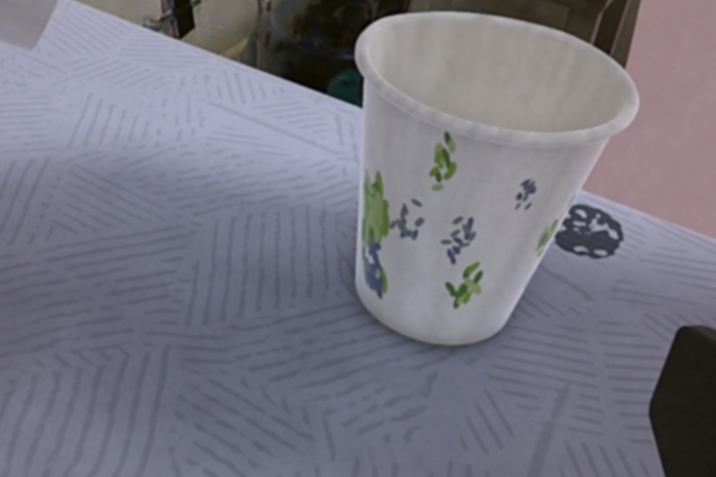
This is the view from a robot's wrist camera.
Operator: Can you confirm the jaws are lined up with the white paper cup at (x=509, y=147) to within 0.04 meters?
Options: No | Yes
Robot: No
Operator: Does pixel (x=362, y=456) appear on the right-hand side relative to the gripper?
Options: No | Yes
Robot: Yes
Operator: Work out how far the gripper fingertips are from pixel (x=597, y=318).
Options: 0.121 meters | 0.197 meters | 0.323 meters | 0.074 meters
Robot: 0.197 meters
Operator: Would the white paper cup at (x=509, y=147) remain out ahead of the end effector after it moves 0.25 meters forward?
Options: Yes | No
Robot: No
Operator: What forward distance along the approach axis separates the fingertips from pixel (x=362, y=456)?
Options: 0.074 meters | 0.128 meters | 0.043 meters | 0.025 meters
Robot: 0.074 meters
